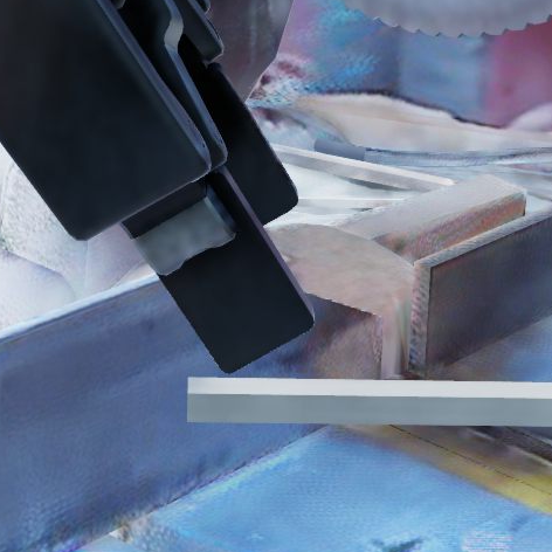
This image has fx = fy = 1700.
The camera depth at the spot at (263, 526) is 56.0 cm.
The spot at (199, 271) is at a depth of 32.5 cm.
The depth of the spot at (525, 109) exceeds that of the spot at (497, 294) by 46.0 cm.
